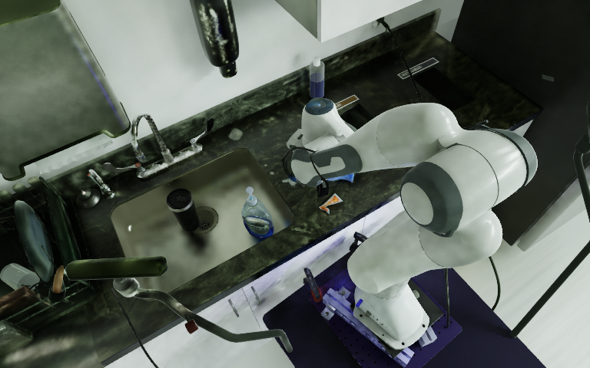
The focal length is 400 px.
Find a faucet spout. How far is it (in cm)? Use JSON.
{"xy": [133, 128], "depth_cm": 114.3}
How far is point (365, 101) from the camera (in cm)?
156.8
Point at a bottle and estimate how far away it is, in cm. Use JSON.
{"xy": [259, 219], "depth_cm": 128.8}
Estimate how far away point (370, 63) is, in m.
1.70
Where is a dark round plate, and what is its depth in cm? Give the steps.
Position in the image: (28, 230)
Opposite edges: (20, 200), (49, 280)
Size in pixels = √((49 − 20)² + (280 − 200)²) = 85 px
True size ≈ 22.6 cm
Depth = focal length × true size / size in pixels = 400 × 22.6 / 85 = 106.4 cm
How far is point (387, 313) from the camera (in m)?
1.05
